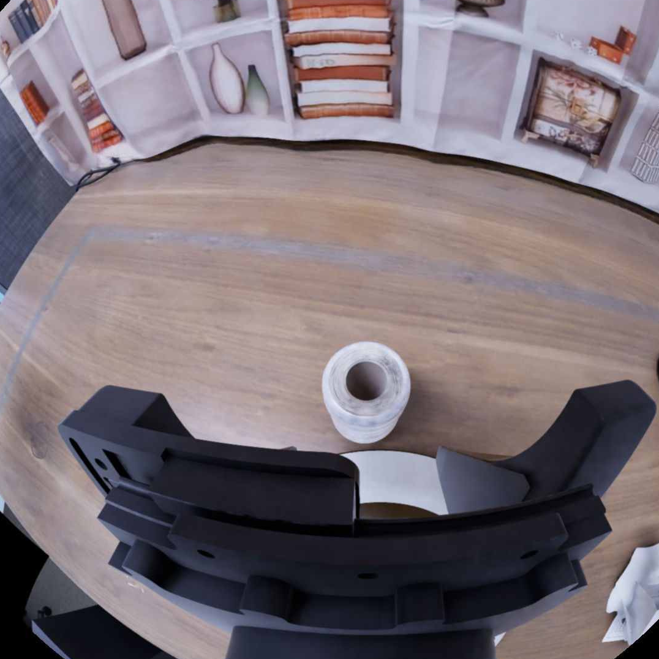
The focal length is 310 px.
Tell me the distance from the viewpoint to the spot at (374, 330). The depth is 28.6 centimetres.
Range to the spot at (452, 413)? Somewhere near 24.4 centimetres.
camera to the spot at (299, 183) distance pls Approximately 39.6 centimetres.
distance the spot at (452, 413) and the white thread spool at (362, 415) ~12.8 centimetres
What depth does the camera see the white thread spool at (362, 415) at? Roughly 15.4 centimetres from the viewpoint.
